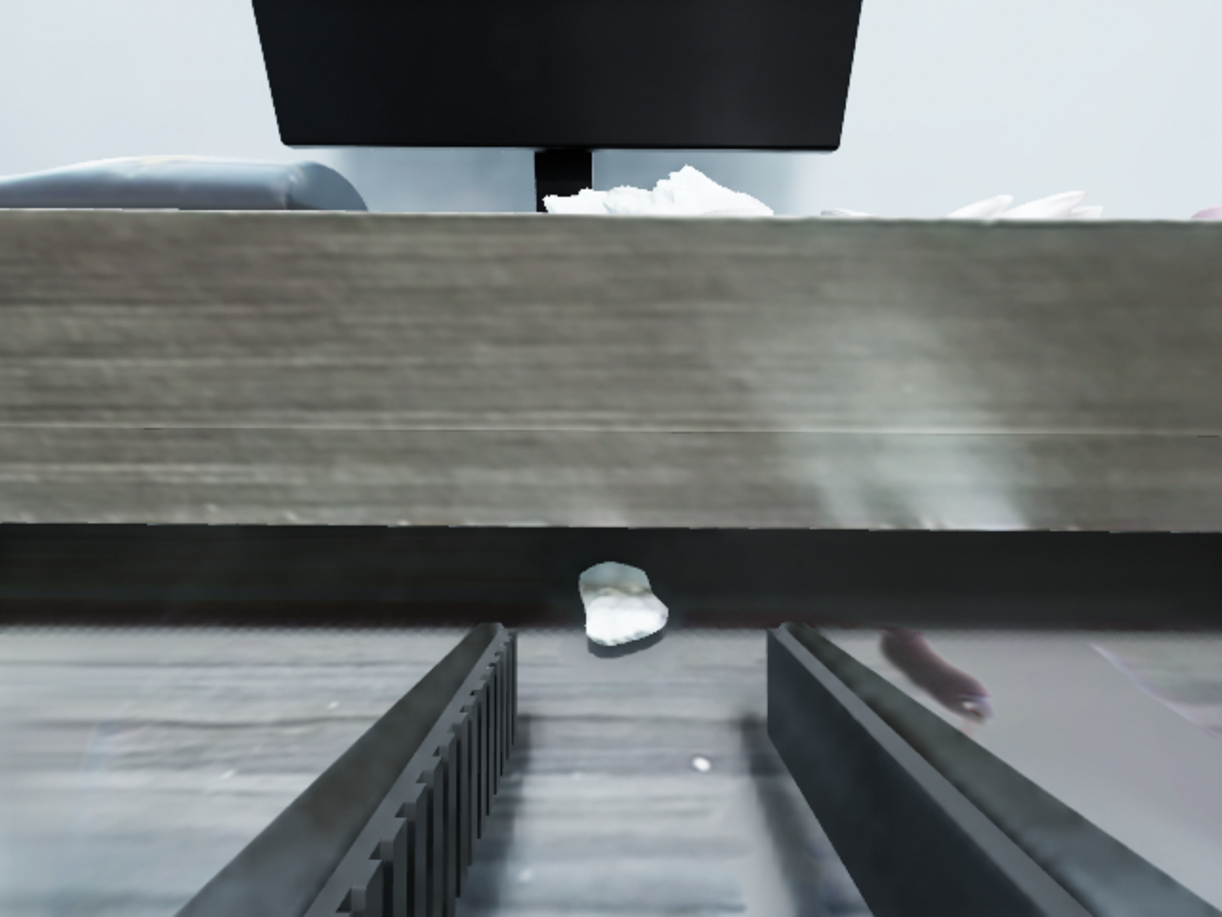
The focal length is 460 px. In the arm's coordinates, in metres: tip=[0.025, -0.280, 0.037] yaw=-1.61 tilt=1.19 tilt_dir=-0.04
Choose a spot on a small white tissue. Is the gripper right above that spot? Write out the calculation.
Small white tissue: pixel (613, 597)
Where the gripper would land: (637, 775)
Error right in the image: about -0.005 m
Error up in the image: about 0.044 m
Image right, in the arm's axes = (cos(yaw), sin(yaw)) = (cos(-1.61), sin(-1.61)) = (-0.039, -0.999)
Image up, in the arm's axes = (-sin(yaw), cos(yaw)) = (0.999, -0.039)
Move = error right * image right + error up * image up = -0.005 * (-0.039, -0.999) + 0.044 * (0.999, -0.039) = (0.044, 0.003) m
New position = tip + move = (0.025, -0.280) + (0.044, 0.003) = (0.069, -0.277) m
Distance to move = sqrt(0.044^2 + 0.003^2) = 0.044 m
Lined up (within 0.02 m)? 0.044 >= 0.02, so no
